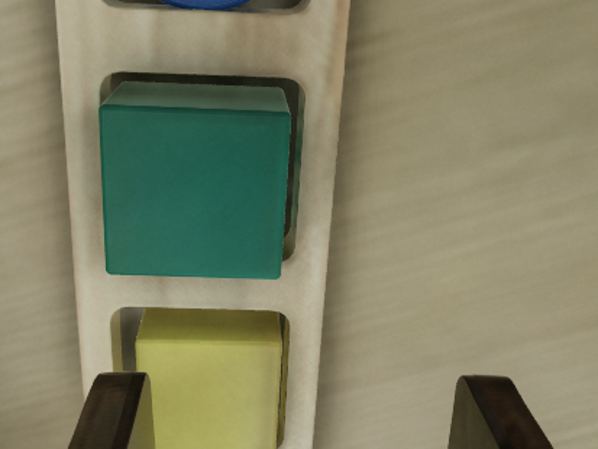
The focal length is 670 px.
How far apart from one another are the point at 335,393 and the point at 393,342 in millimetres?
20

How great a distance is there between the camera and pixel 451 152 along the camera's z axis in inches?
5.98

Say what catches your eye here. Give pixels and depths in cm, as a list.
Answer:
- green block (170,219): 12.3 cm

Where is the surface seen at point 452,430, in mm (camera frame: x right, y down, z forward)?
(22, 30, 99)

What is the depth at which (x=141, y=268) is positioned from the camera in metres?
0.126

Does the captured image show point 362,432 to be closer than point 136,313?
No

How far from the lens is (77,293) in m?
0.142

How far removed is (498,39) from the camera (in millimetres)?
143

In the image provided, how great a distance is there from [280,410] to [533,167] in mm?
85

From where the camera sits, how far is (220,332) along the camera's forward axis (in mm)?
146

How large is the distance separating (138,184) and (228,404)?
57mm

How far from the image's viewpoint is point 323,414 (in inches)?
6.94

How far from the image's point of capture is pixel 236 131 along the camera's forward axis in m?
0.118

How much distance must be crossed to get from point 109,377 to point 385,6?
0.093 meters

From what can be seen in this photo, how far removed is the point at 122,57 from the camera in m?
0.124

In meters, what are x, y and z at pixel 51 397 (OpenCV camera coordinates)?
(-0.064, 0.044, 0.168)

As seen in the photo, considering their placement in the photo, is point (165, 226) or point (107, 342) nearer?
point (165, 226)
